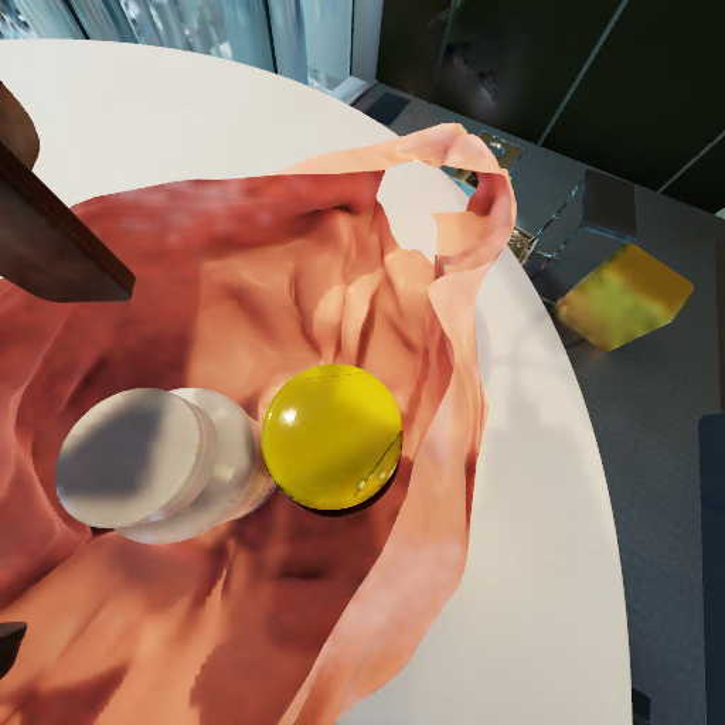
> Okay, how far behind the point at (482, 272) does the point at (499, 271) sit?
about 14.6 centimeters
> How far away from the viewer does the yellow pouffe @ (637, 306) sit?
about 122.9 centimeters
> Need depth of the point at (336, 636) from the camera.
about 6.1 centimeters
> What's the spatial distance between the point at (421, 435) and the point at (109, 374)?
about 20.0 centimeters
> Which of the point at (290, 388) and the point at (421, 435) is the camera farther from?
the point at (421, 435)
> Depth-wise, which is further back, the point at (404, 724) or the point at (109, 374)?
the point at (109, 374)
